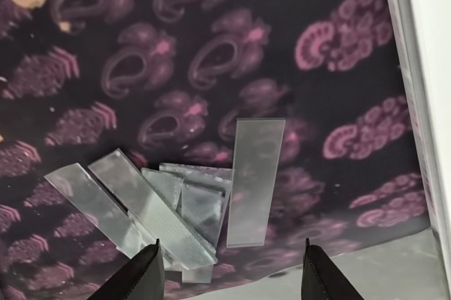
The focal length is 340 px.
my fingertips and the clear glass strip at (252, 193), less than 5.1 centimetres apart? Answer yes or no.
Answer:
no
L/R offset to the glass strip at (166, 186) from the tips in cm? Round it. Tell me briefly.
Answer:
For the glass strip at (166, 186): 4 centimetres to the left.
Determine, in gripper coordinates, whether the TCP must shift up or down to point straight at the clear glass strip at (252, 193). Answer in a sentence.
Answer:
For pointing at the clear glass strip at (252, 193), the required vertical shift in the end effector's frame is down.
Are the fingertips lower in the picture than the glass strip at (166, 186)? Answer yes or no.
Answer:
Yes.
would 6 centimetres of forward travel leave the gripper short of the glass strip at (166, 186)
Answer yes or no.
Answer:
yes
